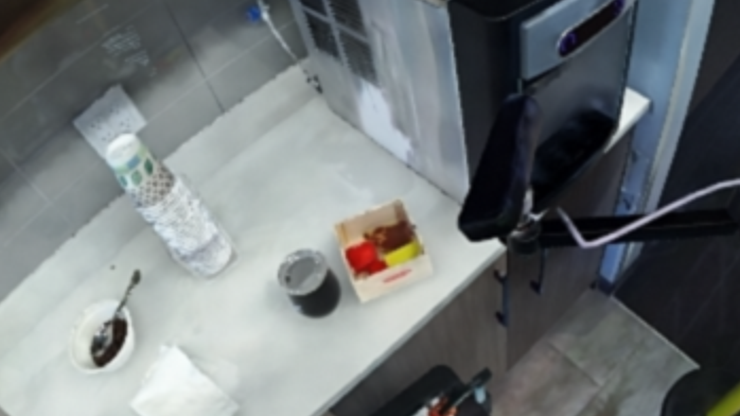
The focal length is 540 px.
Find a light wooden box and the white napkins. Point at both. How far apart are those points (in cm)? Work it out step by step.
Light wooden box: pixel (401, 276), depth ≈ 88.4 cm
White napkins: pixel (177, 383), depth ≈ 87.0 cm
Difference in the image plane ≈ 43.5 cm
Depth difference = 88.4 - 87.0 = 1.4 cm
Distance = √(difference in the image plane² + depth difference²) = √(43.5² + 1.4²) = 43.5 cm
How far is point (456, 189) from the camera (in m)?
0.946
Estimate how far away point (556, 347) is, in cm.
165.2
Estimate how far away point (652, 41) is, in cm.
91.6
